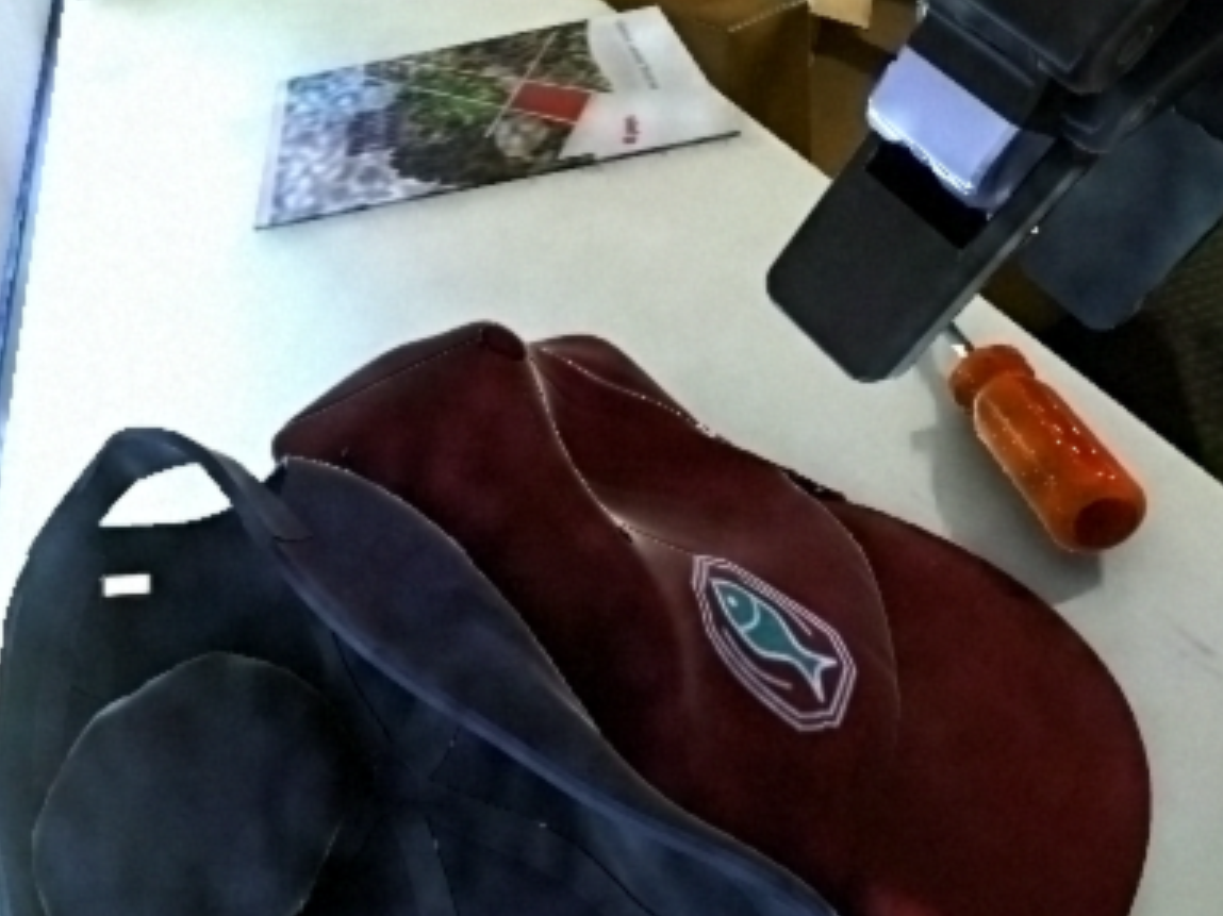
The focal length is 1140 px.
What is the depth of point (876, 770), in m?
0.29
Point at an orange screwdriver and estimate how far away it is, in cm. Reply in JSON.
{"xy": [1001, 384], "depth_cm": 39.4}
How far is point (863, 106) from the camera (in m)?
1.34
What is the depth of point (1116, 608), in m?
0.35
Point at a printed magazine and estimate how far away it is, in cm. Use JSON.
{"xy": [483, 119], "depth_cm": 70.4}
